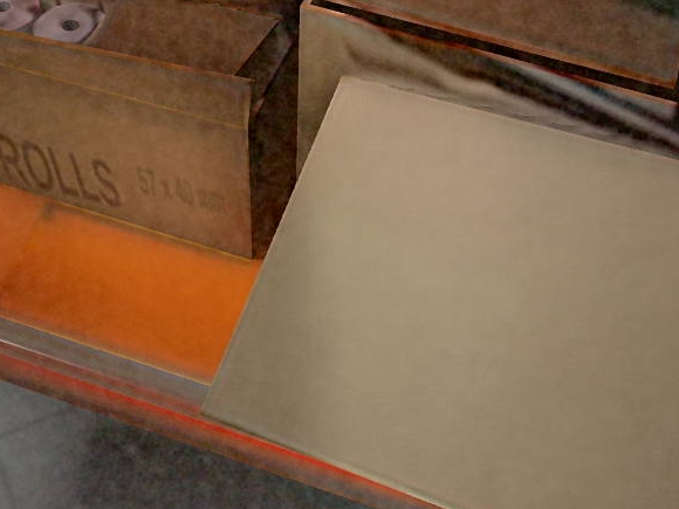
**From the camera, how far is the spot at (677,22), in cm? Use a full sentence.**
The range from the camera to the spot at (677,22) is 39.4 cm.

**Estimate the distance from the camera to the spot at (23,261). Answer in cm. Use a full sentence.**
Looking through the camera, the spot at (23,261) is about 67.5 cm away.

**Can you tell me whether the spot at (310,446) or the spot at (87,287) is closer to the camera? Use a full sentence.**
Out of the spot at (310,446) and the spot at (87,287), closest to the camera is the spot at (310,446).

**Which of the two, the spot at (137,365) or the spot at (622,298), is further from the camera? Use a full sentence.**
In this photo, of the spot at (137,365) and the spot at (622,298), the more distant one is the spot at (137,365).

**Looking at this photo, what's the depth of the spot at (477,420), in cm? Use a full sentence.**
As far as I can tell, the spot at (477,420) is 37.3 cm from the camera.

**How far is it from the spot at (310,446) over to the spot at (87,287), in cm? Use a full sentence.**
As the crow flies, the spot at (310,446) to the spot at (87,287) is 32.6 cm.

